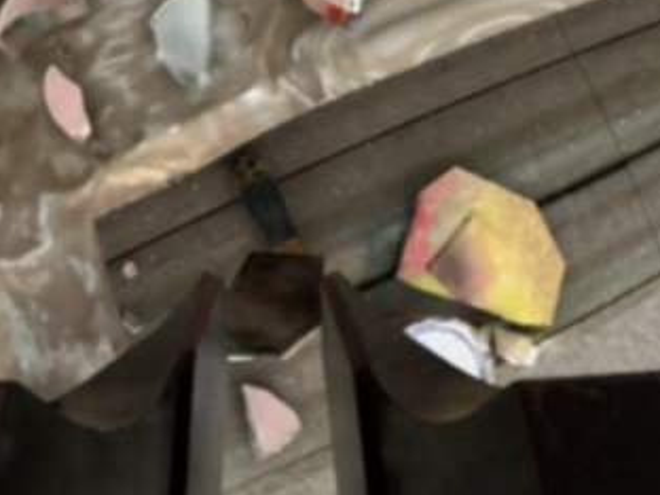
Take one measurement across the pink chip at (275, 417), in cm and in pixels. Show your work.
True size ≈ 3.5 cm
Edge pixels: (247, 423), (297, 414)
Apparent size = sqrt((297 - 247)^2 + (423 - 414)^2) = 51 px
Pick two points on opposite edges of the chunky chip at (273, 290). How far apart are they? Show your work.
True size ≈ 2.4 cm
Edge pixels: (273, 253), (273, 359)
Apparent size = 359 - 253 = 106 px
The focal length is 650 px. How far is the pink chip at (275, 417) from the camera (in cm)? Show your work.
Distance from the camera = focal length * true size / apparent size = 650 * 3.5 / 51 = 44.6 cm
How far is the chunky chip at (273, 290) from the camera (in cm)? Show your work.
Distance from the camera = focal length * true size / apparent size = 650 * 2.4 / 106 = 14.7 cm
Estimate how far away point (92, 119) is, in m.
0.223
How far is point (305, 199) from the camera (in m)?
0.445
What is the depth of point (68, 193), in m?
0.223
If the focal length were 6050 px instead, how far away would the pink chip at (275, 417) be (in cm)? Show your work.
Distance from the camera = focal length * true size / apparent size = 6050 * 3.5 / 51 = 415.2 cm
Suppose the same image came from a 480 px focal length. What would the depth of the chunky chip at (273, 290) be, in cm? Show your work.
Distance from the camera = focal length * true size / apparent size = 480 * 2.4 / 106 = 10.9 cm
